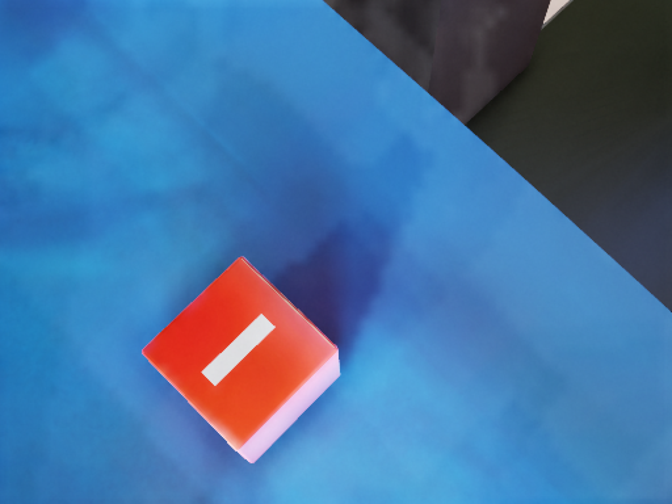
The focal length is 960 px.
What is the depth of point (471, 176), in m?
0.244
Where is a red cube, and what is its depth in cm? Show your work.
Pixel: (271, 345)
Opposite edges: (195, 408), (296, 307)
Size in the image = √((296 - 195)² + (408 - 307)²) = 143 px
True size ≈ 3.0 cm
Depth = focal length · true size / size in the image = 960 · 3.0 / 143 = 20.1 cm
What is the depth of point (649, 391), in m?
0.227
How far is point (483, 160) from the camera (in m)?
0.246
